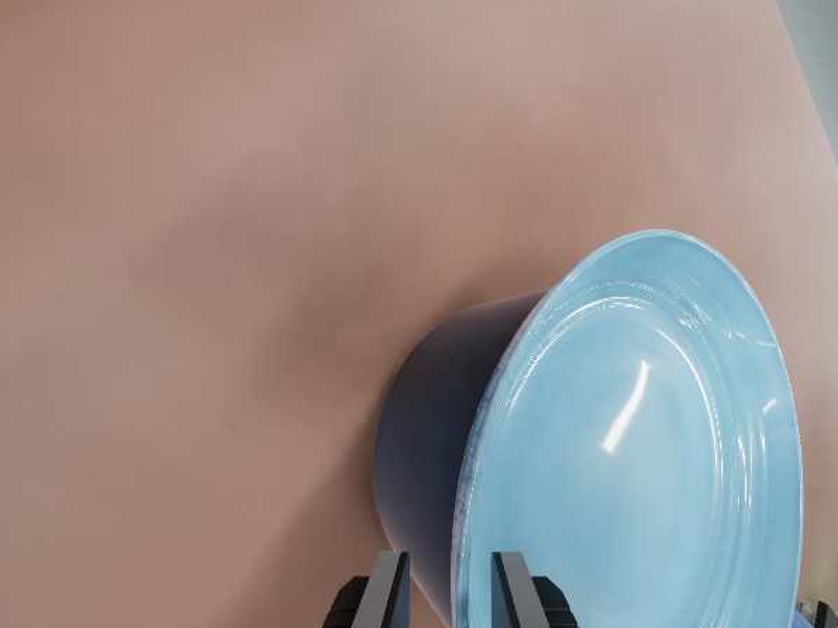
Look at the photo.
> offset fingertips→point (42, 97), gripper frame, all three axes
left by 0.143 m, up by 0.144 m, forward by 0.041 m
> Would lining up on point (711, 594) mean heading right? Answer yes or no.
yes
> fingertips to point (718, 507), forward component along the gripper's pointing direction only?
~0.109 m
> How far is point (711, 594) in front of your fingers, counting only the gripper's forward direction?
~0.098 m
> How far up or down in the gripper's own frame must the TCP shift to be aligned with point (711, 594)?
down by 0.059 m
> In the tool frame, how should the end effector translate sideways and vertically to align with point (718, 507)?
right by 0.134 m, down by 0.024 m
